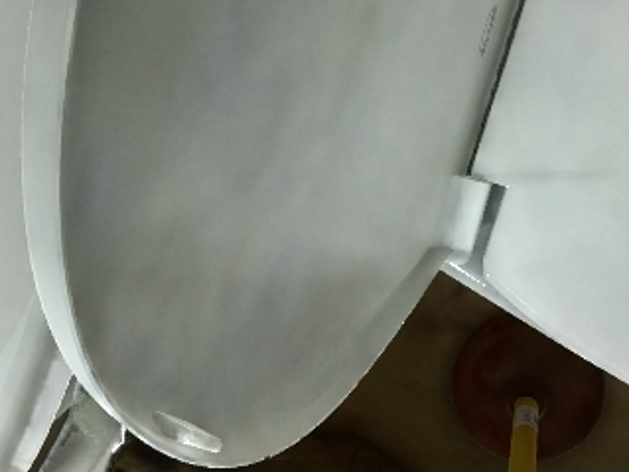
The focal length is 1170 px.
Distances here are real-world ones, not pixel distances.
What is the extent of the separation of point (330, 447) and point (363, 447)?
3.4 centimetres

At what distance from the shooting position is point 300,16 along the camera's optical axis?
366 millimetres

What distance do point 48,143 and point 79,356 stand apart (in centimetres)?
5.9

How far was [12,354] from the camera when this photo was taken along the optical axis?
32.0cm

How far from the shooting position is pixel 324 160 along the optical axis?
17.06 inches

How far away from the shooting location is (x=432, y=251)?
0.65 m

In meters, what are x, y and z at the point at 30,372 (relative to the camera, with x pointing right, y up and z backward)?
(-0.077, -0.037, -0.324)

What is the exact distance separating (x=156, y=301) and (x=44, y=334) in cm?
3.1

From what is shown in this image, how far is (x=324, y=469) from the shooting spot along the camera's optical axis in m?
1.09

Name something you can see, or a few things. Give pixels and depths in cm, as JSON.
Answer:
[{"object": "plunger", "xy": [531, 423], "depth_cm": 98.1}, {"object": "white toilet lid", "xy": [316, 182], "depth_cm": 43.2}]

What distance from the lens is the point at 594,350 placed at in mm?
666

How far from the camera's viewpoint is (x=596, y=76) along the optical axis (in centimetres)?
63.6

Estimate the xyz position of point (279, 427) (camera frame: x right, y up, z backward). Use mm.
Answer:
(-14, -77, -468)

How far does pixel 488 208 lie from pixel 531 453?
30.5 cm

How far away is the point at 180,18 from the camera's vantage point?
292 mm

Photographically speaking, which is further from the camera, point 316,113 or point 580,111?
point 580,111
